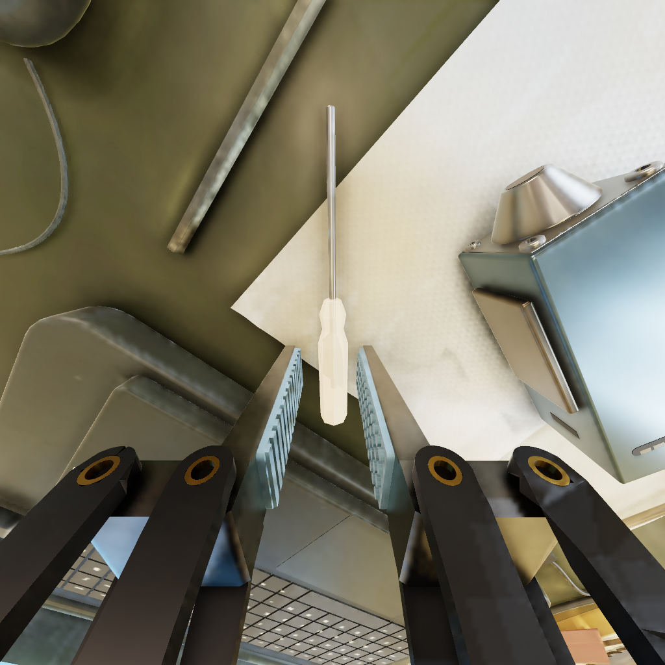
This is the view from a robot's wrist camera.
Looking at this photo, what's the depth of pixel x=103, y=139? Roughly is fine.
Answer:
about 9 centimetres
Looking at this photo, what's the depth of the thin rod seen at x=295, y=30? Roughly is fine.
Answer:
about 7 centimetres
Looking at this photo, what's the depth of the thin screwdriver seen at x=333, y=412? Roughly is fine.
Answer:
about 12 centimetres
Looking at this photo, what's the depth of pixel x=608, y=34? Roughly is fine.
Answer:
about 8 centimetres
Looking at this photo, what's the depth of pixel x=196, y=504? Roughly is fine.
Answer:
about 4 centimetres
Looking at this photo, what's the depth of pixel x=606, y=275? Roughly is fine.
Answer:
about 7 centimetres
